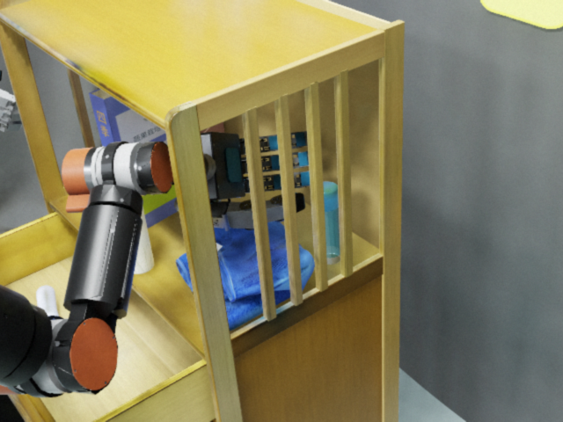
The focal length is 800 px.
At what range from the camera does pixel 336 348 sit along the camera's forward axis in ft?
4.292

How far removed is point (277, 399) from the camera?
126.7cm

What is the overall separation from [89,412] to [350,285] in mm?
452

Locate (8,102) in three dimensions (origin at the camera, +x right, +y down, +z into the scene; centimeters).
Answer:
(-55.2, -22.0, 160.0)

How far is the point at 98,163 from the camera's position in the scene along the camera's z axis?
1.014m

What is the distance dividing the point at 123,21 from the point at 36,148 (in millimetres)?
360

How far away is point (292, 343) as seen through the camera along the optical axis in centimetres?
123.0

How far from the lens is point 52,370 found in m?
0.913

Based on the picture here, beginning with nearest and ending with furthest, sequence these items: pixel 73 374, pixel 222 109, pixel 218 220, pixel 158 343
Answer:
pixel 73 374 → pixel 222 109 → pixel 218 220 → pixel 158 343

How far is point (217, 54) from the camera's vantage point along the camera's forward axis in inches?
42.65

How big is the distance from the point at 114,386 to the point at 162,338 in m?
0.123

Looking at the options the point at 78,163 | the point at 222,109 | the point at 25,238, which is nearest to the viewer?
the point at 222,109

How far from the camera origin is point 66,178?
1026 mm

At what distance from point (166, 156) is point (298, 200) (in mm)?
242

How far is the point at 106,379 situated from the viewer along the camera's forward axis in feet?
3.084

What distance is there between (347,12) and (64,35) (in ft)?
1.385

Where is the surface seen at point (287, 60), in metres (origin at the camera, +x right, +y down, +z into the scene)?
(0.007, -0.198, 1.046)

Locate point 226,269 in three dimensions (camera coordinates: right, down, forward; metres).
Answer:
(-0.082, 0.087, 1.185)

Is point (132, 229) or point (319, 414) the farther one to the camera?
point (319, 414)

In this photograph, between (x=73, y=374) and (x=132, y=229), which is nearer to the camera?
(x=73, y=374)

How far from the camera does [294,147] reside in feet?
4.295

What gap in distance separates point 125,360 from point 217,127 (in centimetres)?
50.7

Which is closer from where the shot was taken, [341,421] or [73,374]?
[73,374]
